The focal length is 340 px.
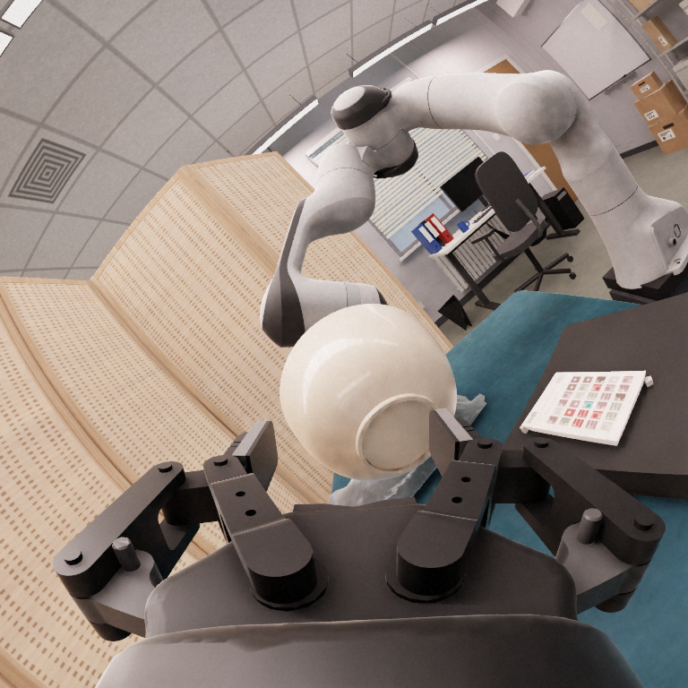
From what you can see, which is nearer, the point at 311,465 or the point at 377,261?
the point at 311,465

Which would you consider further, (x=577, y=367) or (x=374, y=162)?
(x=374, y=162)

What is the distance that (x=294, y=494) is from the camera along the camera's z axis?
1080 millimetres

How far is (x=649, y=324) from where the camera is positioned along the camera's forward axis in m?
0.320

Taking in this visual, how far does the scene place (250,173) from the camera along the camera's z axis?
108.9 cm

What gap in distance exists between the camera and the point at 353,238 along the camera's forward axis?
130.7 cm

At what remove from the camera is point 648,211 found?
0.355m

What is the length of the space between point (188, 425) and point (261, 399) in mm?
245

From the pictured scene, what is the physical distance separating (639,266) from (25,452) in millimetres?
1101

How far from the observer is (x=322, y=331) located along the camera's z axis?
0.197m

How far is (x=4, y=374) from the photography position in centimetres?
43.9

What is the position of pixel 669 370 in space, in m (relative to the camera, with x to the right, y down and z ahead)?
(0.356, 0.029, 0.250)

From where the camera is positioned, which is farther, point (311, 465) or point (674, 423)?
point (311, 465)

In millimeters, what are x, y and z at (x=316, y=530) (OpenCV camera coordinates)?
(-6, 42, 68)

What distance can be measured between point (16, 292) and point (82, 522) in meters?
0.602

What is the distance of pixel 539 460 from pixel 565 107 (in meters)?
0.491

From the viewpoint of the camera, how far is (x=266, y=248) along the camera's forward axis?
95.0 cm
